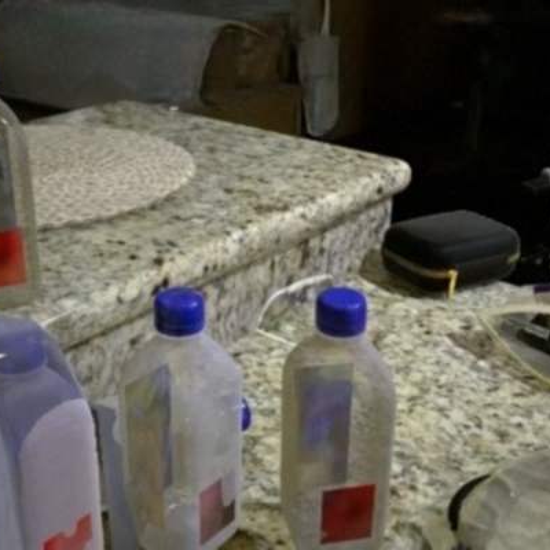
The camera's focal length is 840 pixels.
Check the length of the black case at (414, 250). Round it. Tell me briefly. About 15 centimeters, I think.
Work out which of the translucent bottle at (316, 440) and the round woven placemat at (105, 167) is closer to the camera. Tell me briefly. Should be the translucent bottle.
What's the distance to the black case at (414, 250) from the camera position? Round it. Tell me briefly. Depth: 90 centimeters.
